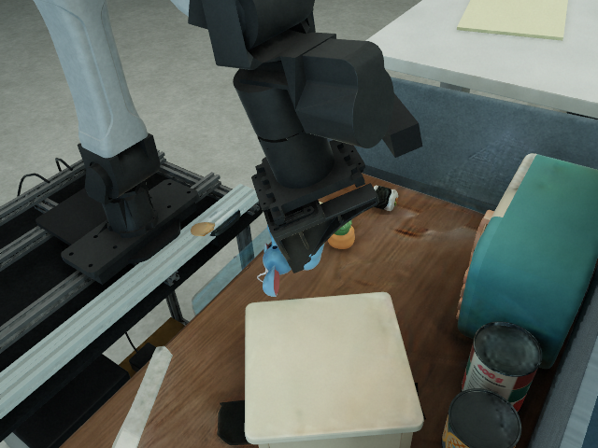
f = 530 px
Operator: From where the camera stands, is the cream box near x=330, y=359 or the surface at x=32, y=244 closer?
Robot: cream box near x=330, y=359
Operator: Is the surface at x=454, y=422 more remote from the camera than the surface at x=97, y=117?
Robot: No.
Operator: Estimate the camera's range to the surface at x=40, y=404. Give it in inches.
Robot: 24.2
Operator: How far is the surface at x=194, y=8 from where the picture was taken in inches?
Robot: 15.3
